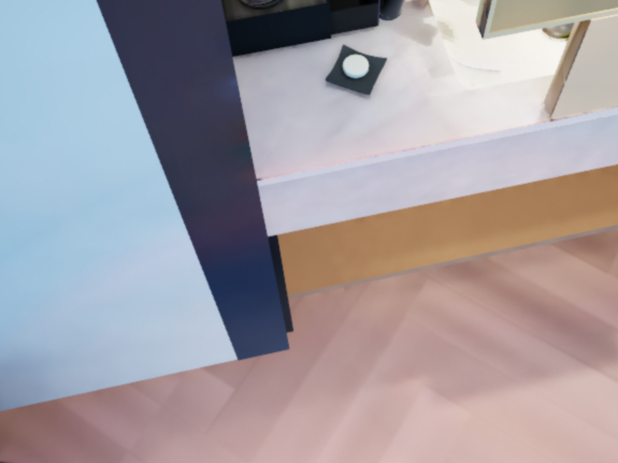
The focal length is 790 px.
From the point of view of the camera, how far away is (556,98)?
1.24 meters

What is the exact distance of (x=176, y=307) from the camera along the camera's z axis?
1.59 meters

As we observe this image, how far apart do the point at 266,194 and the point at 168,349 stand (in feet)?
2.08

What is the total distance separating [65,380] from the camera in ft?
5.96

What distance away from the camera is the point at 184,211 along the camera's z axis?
125.3 cm

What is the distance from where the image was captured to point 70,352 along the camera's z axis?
167.7 cm

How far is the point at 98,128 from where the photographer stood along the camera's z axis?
1.03 m

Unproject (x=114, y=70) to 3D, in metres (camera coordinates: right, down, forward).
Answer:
(-0.228, -0.190, 0.937)

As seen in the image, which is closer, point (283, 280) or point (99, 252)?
point (99, 252)

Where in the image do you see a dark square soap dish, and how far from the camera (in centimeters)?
(356, 85), 131.3 centimeters

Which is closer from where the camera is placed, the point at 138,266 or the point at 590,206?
the point at 138,266

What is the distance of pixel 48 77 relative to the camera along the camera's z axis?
0.93 m

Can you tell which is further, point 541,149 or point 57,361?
point 57,361

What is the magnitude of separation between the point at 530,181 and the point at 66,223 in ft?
2.67

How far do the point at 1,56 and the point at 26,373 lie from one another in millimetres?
1018

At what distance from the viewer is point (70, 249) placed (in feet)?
4.24

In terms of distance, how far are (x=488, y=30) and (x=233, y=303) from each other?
2.655 ft

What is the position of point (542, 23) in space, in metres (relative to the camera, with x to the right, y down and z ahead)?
(0.312, -0.279, 1.054)
